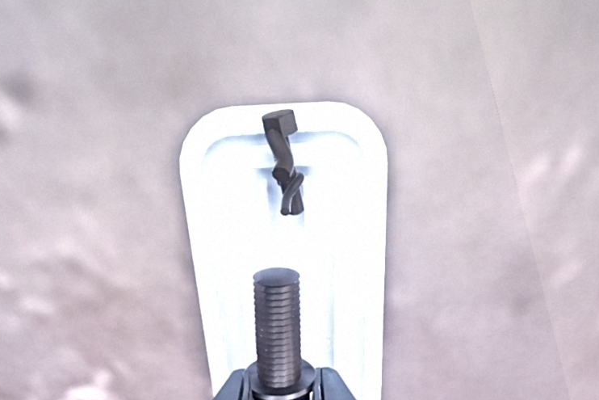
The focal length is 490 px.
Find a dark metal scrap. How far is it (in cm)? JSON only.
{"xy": [283, 173], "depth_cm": 8.5}
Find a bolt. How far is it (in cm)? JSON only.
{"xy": [282, 373], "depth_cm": 8.8}
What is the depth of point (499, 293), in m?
0.120
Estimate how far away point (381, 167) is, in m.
0.103
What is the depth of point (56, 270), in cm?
11.5
